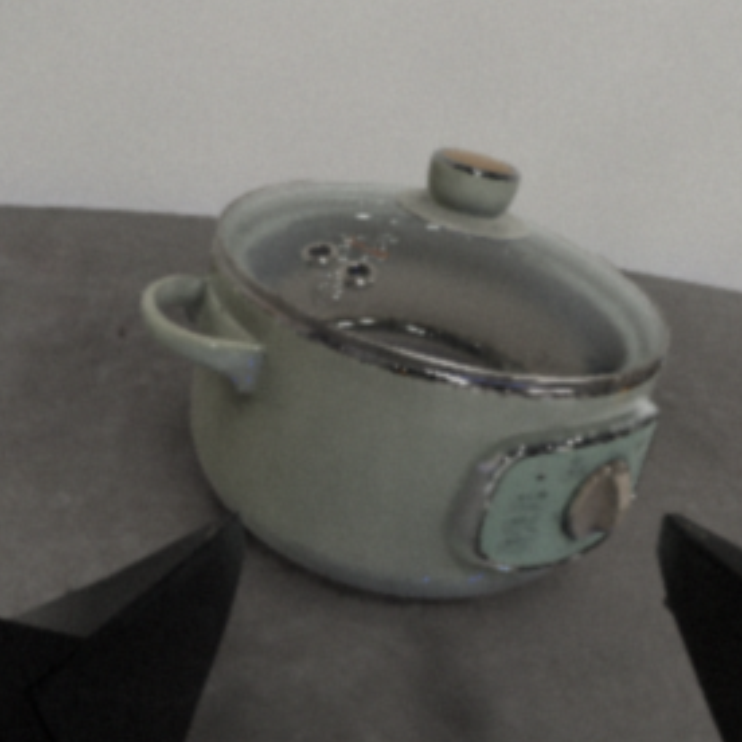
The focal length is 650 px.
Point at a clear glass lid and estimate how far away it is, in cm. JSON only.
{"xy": [547, 302], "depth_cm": 27.1}
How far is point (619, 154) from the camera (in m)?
0.808
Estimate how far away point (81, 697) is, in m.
0.071
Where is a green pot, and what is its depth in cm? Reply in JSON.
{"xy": [396, 496], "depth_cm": 25.3}
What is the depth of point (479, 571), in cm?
28.0
